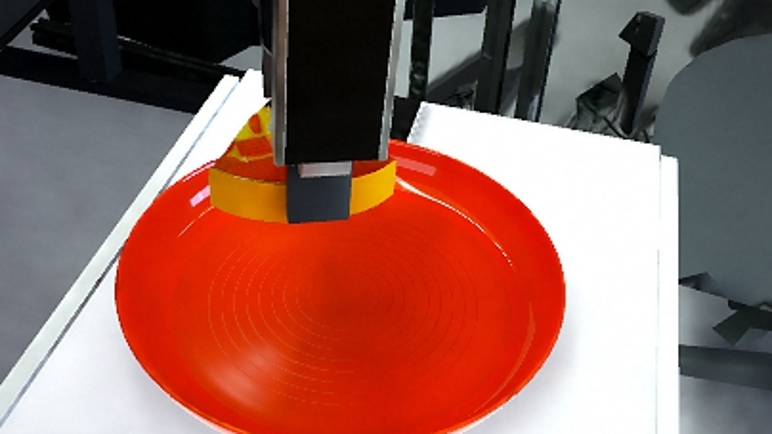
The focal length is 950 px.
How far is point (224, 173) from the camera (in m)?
0.318
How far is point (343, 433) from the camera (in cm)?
35.3
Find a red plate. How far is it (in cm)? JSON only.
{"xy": [268, 322], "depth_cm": 39.1}
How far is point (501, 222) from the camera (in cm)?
44.2
